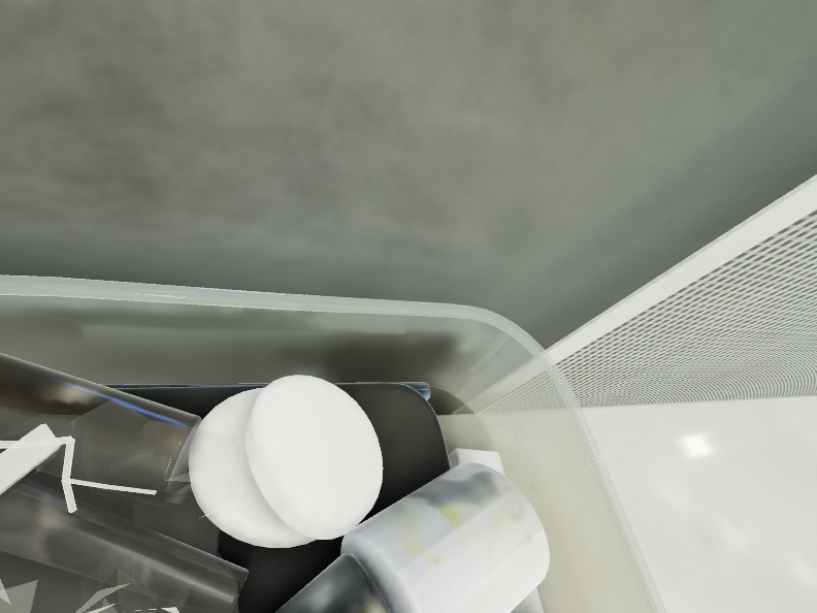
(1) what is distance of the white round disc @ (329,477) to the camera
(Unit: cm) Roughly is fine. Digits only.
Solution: 9
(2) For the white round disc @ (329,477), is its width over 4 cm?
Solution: no
